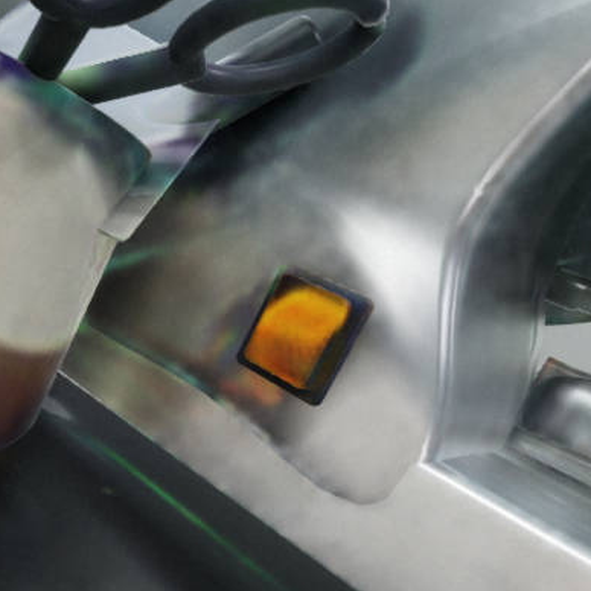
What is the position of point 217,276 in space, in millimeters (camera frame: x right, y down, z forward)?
(-22, -5, 158)

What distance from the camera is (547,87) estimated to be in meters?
0.146

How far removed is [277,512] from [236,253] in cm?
6.6

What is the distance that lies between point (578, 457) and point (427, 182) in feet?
0.668

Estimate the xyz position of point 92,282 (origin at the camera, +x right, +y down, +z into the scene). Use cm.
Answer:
(-5.0, -0.3, 14.1)

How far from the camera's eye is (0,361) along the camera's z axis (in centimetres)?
12.1

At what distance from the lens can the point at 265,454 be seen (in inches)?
5.73

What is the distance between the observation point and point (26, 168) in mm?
112

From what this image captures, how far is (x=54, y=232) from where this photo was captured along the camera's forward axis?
0.121 m

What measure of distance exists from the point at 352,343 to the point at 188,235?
0.055 m

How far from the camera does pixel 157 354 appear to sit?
16.1 centimetres

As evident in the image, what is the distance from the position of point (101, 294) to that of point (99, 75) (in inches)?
2.77

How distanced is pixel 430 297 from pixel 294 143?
0.173 ft

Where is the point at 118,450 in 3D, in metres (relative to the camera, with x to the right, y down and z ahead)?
(-0.058, 0.051, 0.186)

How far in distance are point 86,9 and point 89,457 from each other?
0.395 feet

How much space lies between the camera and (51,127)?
0.113m

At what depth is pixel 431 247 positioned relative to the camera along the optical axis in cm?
15.0

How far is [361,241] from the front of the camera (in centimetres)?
15.1
